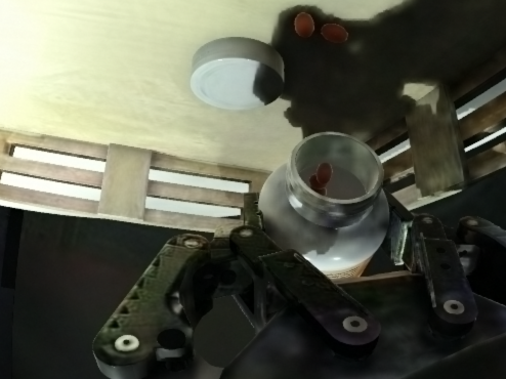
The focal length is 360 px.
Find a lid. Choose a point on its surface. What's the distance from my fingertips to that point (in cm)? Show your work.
Where the fingertips would meet: at (313, 207), depth ≈ 16.8 cm
Lid: at (215, 65), depth ≈ 13.3 cm
Forward = object depth − fingertip depth = 13.3 − 16.8 = -3.5 cm
Right of the fingertips ≈ -4.5 cm
Down from the fingertips ≈ -6.0 cm
Total distance = √(forward² + right² + down²) = √((-3.5)² + (-4.5)² + (-6.0)²) = 8.3 cm
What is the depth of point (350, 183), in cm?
16.5
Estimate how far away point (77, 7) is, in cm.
11.6
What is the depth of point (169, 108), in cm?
18.6
